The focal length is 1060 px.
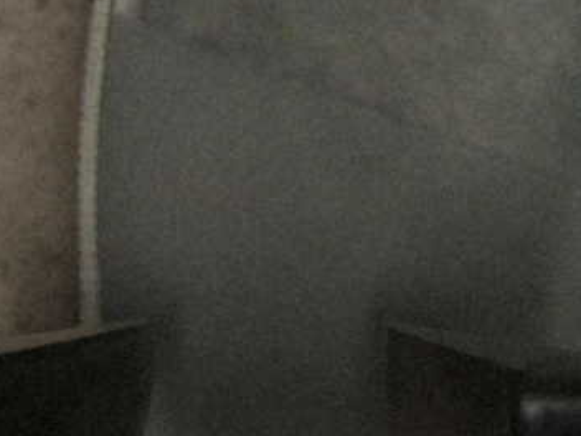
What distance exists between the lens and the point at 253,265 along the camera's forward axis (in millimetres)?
218

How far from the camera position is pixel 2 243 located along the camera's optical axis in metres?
0.213

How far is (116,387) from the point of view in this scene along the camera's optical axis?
153 mm

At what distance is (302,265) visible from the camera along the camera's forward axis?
0.723 ft

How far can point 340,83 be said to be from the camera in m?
0.211

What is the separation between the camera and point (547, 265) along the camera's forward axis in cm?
23.4

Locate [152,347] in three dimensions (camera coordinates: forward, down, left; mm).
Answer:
(177, 21, 23)

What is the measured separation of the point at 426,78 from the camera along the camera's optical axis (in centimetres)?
21.5

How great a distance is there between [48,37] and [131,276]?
1.95 inches

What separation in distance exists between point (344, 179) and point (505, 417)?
0.117m

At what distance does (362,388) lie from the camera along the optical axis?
0.767 ft

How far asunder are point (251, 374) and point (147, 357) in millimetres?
58

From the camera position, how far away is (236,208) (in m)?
0.213

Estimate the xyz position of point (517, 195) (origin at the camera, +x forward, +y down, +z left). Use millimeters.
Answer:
(227, -5, -49)

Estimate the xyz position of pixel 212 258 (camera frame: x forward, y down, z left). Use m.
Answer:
(0.215, 0.008, 0.016)
